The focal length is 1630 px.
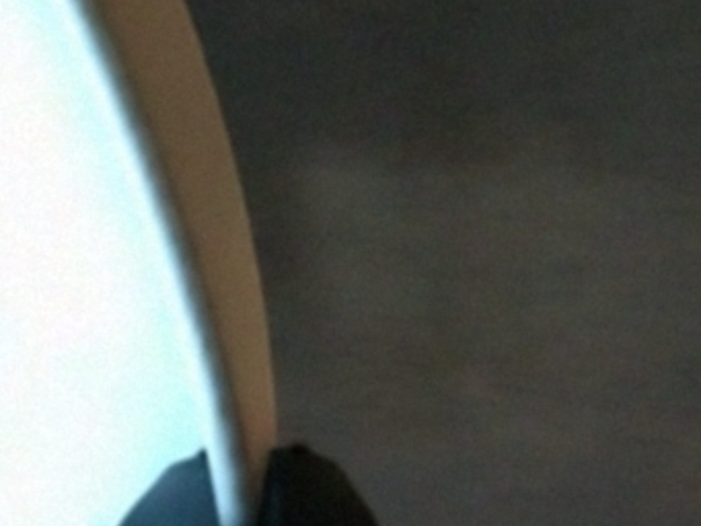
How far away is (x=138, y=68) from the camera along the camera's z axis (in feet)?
0.237

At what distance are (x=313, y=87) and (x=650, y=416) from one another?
0.053 metres

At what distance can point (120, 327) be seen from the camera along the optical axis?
0.107m

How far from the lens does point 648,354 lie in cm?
18.4

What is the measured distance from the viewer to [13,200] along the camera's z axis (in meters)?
0.105

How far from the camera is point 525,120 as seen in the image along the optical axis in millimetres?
180

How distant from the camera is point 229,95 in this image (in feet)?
0.638

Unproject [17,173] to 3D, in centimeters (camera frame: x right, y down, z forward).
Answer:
(-2.1, -0.6, 10.3)

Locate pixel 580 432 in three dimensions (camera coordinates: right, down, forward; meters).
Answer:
(0.026, 0.019, 0.191)

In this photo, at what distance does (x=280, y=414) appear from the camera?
20.9 centimetres

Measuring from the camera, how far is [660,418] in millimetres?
186

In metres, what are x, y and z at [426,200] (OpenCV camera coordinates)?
(0.009, -0.007, 0.189)

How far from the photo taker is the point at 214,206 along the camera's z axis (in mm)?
82
